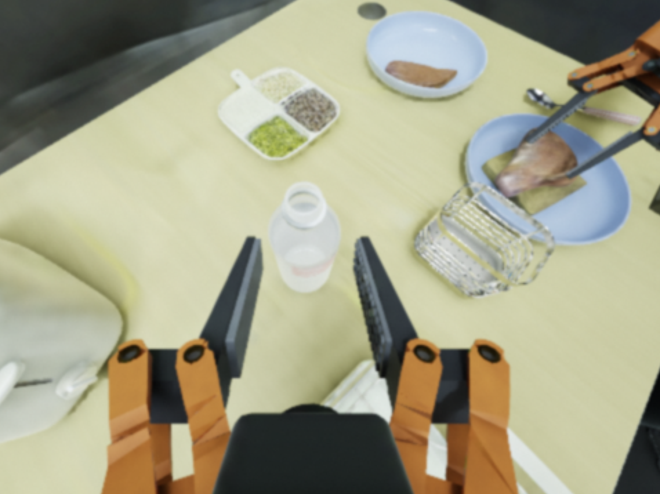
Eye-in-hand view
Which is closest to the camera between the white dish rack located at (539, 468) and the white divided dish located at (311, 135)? The white dish rack
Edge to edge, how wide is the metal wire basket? About 0.128 metres
